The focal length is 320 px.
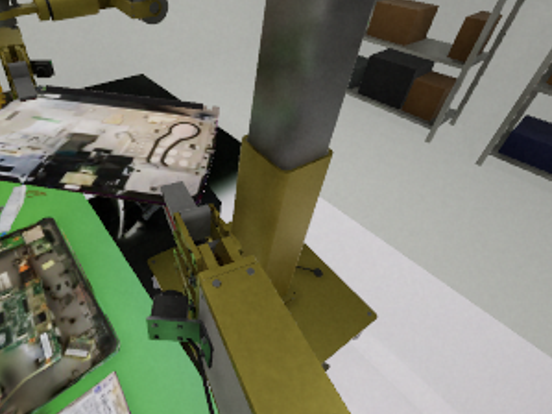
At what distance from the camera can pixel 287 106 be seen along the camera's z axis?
21.24 inches

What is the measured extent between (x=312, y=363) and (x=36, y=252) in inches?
18.67

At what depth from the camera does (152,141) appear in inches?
13.82

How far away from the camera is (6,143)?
0.30 metres

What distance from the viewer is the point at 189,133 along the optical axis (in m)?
0.38

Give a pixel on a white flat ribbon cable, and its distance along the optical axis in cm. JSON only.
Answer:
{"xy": [17, 194], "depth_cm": 52.8}

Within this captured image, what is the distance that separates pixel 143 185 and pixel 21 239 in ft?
1.09

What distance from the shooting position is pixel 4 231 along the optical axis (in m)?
0.47

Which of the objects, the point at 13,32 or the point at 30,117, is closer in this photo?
the point at 30,117

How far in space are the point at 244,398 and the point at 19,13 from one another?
77.8 cm

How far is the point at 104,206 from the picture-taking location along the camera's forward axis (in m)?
0.93

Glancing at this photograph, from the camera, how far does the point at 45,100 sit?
0.37 metres

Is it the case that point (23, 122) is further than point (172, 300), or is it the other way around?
point (23, 122)

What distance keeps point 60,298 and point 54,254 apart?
0.08 metres

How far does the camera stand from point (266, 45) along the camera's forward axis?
513mm

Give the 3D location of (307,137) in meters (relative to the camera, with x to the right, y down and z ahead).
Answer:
(0.050, -0.131, 0.594)

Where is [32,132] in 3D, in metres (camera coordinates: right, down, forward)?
(-0.290, -0.087, 0.322)

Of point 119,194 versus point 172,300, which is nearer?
point 172,300
